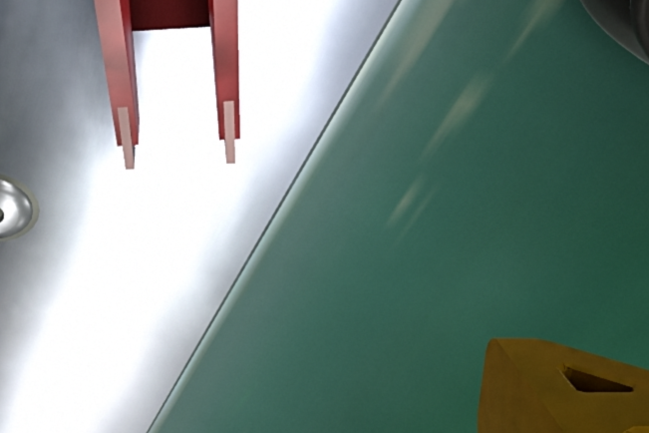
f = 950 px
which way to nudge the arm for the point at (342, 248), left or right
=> right
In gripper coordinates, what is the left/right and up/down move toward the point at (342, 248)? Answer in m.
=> 0.029 metres right; 0.069 metres down
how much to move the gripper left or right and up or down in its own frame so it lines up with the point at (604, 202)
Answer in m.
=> 0.088 metres right; 0.056 metres down
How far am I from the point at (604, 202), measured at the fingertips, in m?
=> about 0.151 metres
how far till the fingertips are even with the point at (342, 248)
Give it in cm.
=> about 10.7 centimetres
